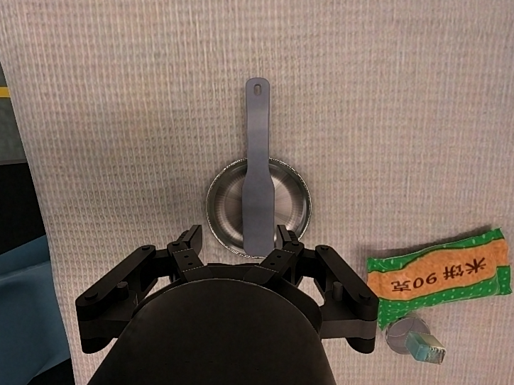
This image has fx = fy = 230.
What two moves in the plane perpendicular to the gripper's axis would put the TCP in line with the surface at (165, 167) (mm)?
It's 102mm left and 48mm up.

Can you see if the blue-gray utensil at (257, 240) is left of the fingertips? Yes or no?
No.

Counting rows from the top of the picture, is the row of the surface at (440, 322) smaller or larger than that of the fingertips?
The row number is larger for the surface at (440, 322).

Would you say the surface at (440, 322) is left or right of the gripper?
Right, no doubt.

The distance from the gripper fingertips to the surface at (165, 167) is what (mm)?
Approximately 157mm.

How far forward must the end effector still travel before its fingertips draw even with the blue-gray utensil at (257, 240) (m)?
Roughly 0.072m.

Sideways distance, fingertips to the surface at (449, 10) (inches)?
Estimate: 9.5in right.

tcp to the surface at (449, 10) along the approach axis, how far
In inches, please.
4.2in more.

